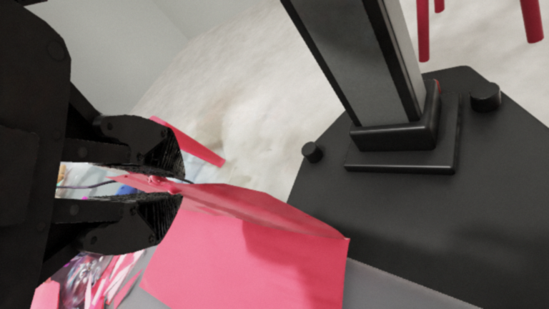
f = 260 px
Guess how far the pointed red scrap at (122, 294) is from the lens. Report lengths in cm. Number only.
27.0
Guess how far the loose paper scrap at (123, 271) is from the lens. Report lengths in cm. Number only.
29.2
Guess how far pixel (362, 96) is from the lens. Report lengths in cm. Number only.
54.6
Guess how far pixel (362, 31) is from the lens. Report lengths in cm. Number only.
42.4
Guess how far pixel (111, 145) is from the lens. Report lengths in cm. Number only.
10.8
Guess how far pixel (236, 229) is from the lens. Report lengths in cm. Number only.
22.2
